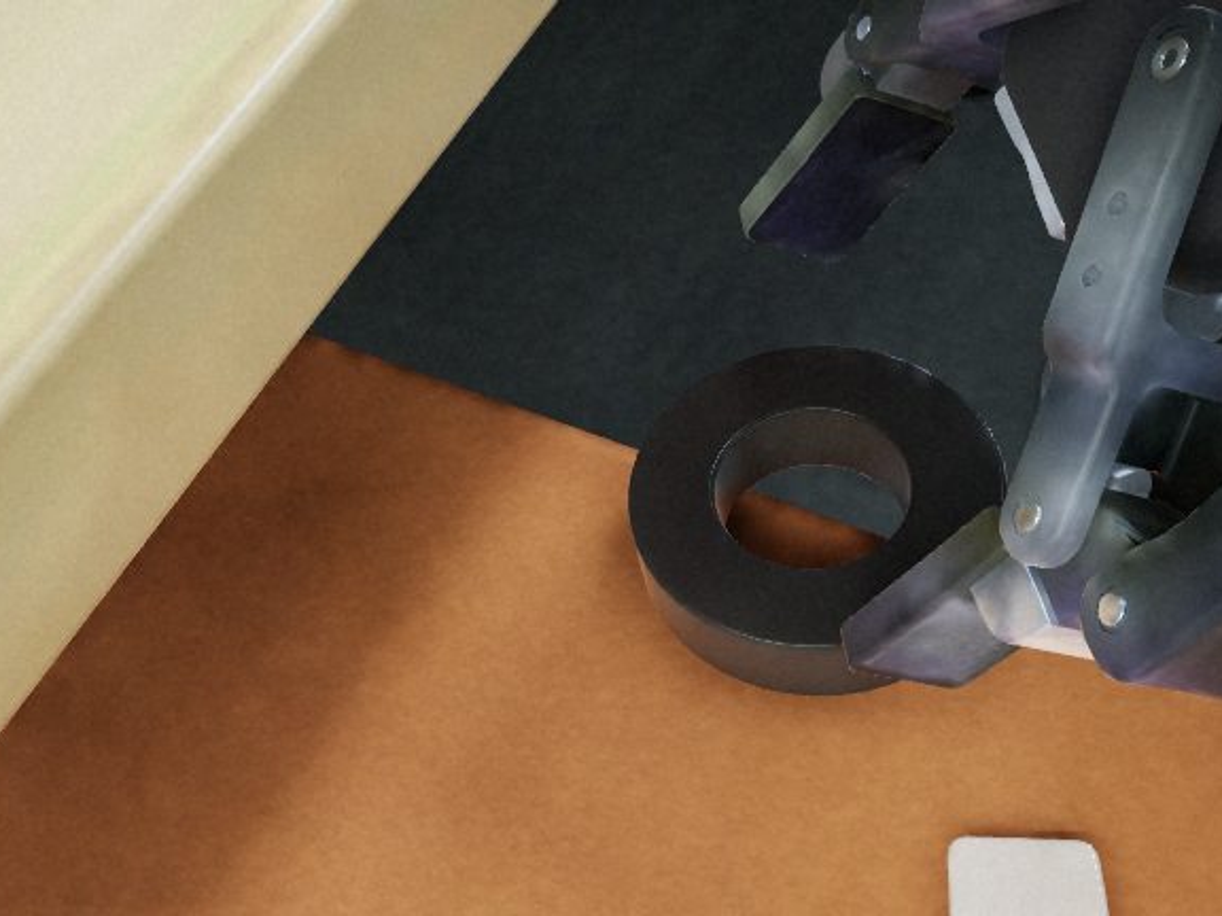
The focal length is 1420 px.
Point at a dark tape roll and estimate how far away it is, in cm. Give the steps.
Location: (707, 439)
Opposite edges: (710, 663), (892, 356)
Apparent size = √((892 − 710)² + (663 − 356)²) = 357 px
True size ≈ 6.8 cm
Distance from the camera = focal length × true size ÷ apparent size = 1420 × 6.8 ÷ 357 = 27.0 cm
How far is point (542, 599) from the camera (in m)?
0.279
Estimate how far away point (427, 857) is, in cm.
25.5
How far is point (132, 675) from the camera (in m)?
0.295
